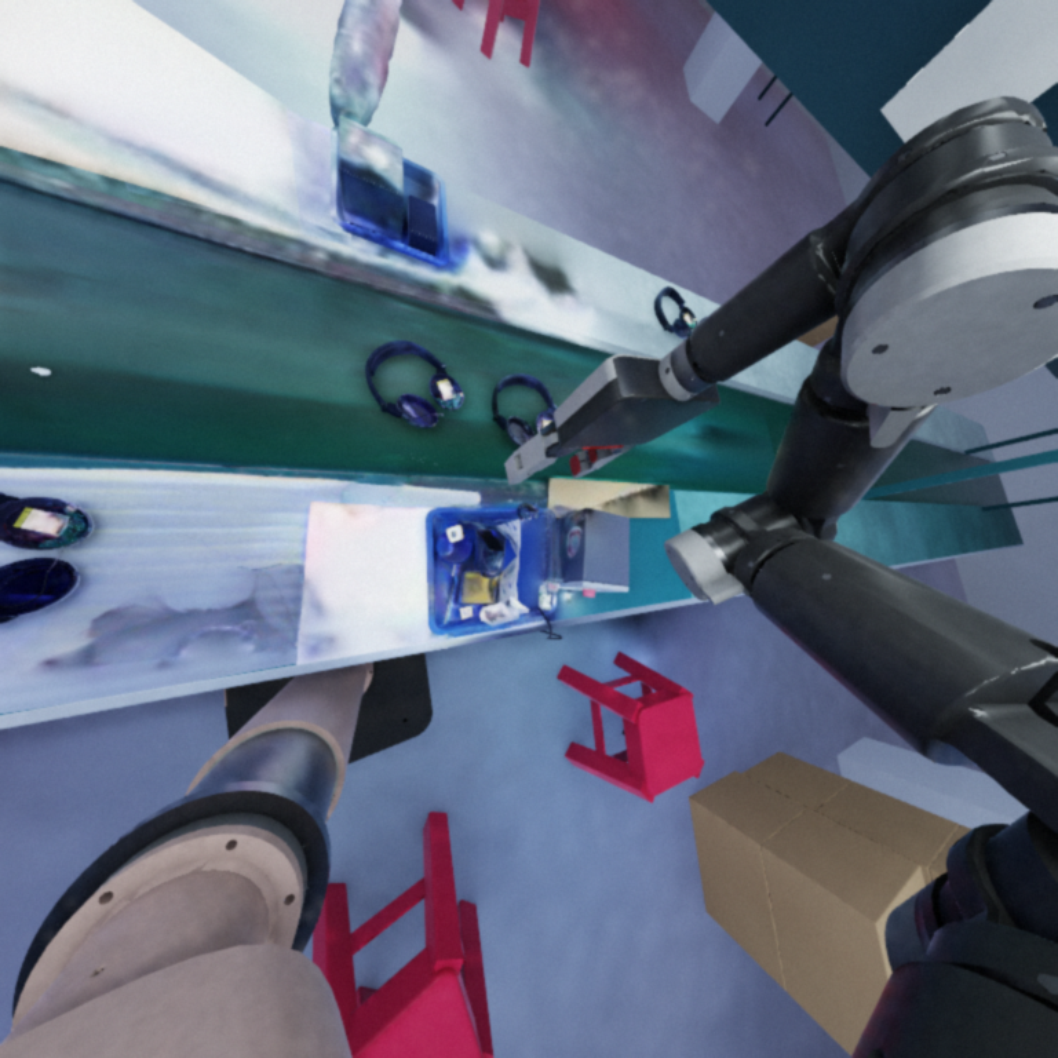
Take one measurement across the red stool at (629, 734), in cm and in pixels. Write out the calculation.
Actual size ≈ 59.1 cm
Opposite edges: (617, 655), (640, 797)
Size in pixels = √((640 - 617)² + (797 - 655)²) = 144 px
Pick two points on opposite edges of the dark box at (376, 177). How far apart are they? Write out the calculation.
Actual size ≈ 11.7 cm
Opposite edges: (340, 177), (403, 177)
Size in pixels = 403 - 340 = 63 px
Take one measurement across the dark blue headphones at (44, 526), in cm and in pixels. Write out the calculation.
Actual size ≈ 6.7 cm
Opposite edges: (42, 549), (48, 497)
Size in pixels = √((48 - 42)² + (549 - 497)²) = 52 px
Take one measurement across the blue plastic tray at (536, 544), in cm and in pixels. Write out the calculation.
Actual size ≈ 26.8 cm
Opposite edges: (427, 571), (556, 571)
Size in pixels = 556 - 427 = 129 px
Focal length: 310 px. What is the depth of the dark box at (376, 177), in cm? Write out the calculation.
Distance = focal length · actual size / size in pixels = 310 · 11.7 / 63 = 57.6 cm
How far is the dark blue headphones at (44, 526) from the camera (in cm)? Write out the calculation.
Distance = focal length · actual size / size in pixels = 310 · 6.7 / 52 = 39.9 cm
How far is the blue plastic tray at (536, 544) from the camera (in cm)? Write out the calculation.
Distance = focal length · actual size / size in pixels = 310 · 26.8 / 129 = 64.4 cm
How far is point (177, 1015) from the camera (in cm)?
10.1
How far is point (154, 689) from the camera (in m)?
0.42
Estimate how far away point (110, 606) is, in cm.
41.4
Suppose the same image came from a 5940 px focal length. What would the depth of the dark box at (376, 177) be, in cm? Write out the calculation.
Distance = focal length · actual size / size in pixels = 5940 · 11.7 / 63 = 1103.1 cm
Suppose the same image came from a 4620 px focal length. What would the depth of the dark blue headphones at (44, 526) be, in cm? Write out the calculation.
Distance = focal length · actual size / size in pixels = 4620 · 6.7 / 52 = 595.3 cm
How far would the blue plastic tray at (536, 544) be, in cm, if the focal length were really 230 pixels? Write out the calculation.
Distance = focal length · actual size / size in pixels = 230 · 26.8 / 129 = 47.8 cm
